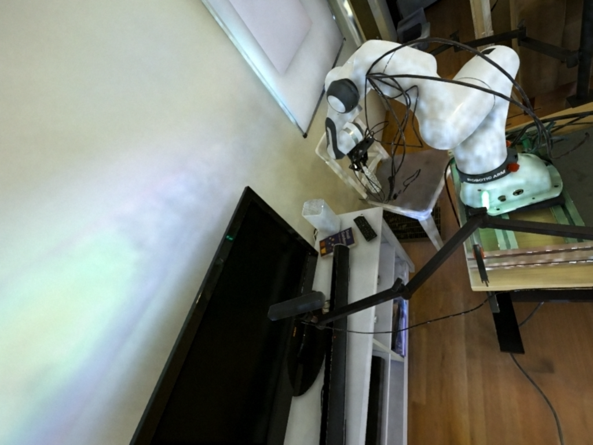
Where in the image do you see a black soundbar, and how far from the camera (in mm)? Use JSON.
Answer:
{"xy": [335, 375], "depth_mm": 817}

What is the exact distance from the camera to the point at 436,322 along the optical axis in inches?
52.64

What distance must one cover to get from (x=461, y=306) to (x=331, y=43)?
204.1 cm

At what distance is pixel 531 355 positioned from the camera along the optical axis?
1.056m

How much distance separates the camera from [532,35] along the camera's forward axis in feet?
4.433

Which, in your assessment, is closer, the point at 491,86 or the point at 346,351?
the point at 491,86

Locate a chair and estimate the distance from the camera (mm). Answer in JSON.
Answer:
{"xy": [357, 188], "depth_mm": 1470}

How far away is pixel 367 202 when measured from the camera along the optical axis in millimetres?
1526

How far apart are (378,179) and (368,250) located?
24.13 inches

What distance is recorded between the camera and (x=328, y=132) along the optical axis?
100.7 centimetres

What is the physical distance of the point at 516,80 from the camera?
6.349ft

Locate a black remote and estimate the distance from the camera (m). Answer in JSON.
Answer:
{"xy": [363, 222], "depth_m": 1.178}

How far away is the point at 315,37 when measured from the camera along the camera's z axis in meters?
1.702

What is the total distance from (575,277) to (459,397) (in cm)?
88.9

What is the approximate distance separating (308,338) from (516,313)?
1028 millimetres

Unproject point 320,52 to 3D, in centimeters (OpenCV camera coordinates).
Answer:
(17.3, -122.4, 173.4)

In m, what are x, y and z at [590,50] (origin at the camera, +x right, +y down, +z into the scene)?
(0.825, -0.481, 0.674)

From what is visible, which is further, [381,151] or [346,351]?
[381,151]

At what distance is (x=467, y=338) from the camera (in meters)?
1.219

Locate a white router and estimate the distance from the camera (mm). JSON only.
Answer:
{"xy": [319, 221], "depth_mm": 1197}

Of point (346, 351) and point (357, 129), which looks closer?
point (346, 351)

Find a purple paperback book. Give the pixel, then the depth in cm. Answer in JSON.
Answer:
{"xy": [348, 237], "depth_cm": 117.5}
